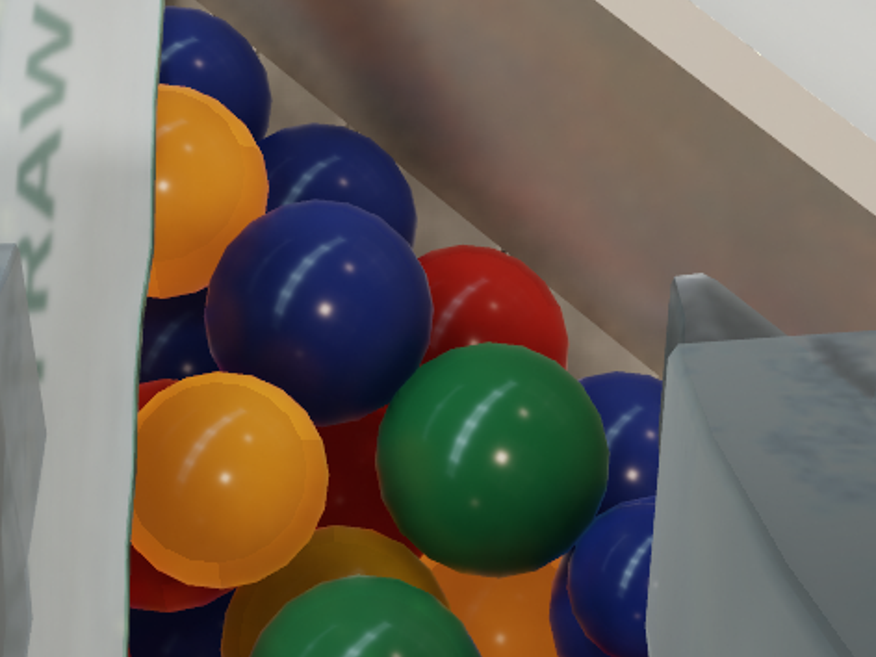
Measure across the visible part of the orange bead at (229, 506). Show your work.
Actual span ≈ 1.5 cm
Edge pixels: (225, 588), (236, 373)
Apparent span = √((236 - 225)² + (588 - 373)²) = 215 px
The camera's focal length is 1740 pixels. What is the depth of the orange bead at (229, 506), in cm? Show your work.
Distance from the camera = focal length · actual span / apparent span = 1740 · 1.5 / 215 = 12.1 cm
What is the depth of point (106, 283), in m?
0.115
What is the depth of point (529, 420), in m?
0.133
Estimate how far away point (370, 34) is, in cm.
15.7
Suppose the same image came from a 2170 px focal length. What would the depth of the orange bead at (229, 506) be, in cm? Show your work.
Distance from the camera = focal length · actual span / apparent span = 2170 · 1.5 / 215 = 15.1 cm
